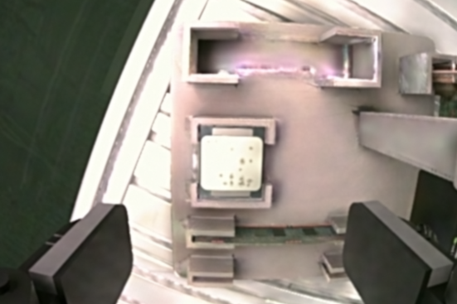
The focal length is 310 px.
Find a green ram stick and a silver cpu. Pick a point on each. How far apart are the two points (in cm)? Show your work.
Green ram stick: at (311, 237), depth: about 21.1 cm
Silver cpu: at (219, 150), depth: about 21.3 cm
Difference in the image plane: about 9.4 cm
Depth difference = 21.3 - 21.1 = 0.2 cm
Total distance = sqrt(difference in the image plane^2 + depth difference^2) = sqrt(9.4^2 + 0.2^2) = 9.4 cm
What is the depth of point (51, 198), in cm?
109.0
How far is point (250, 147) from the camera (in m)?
0.21
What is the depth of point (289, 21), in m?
0.23
